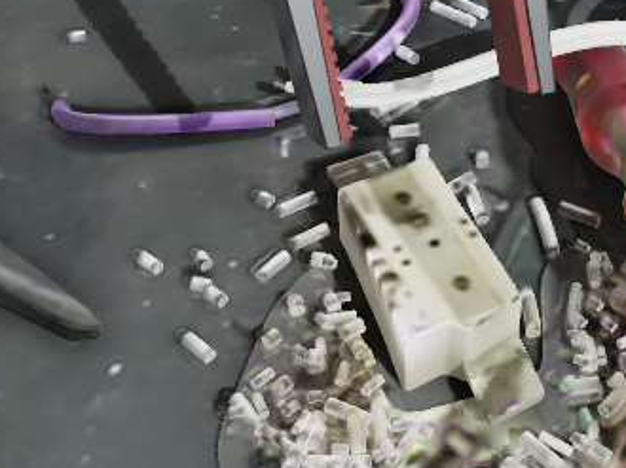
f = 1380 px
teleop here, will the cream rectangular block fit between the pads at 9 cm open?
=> yes
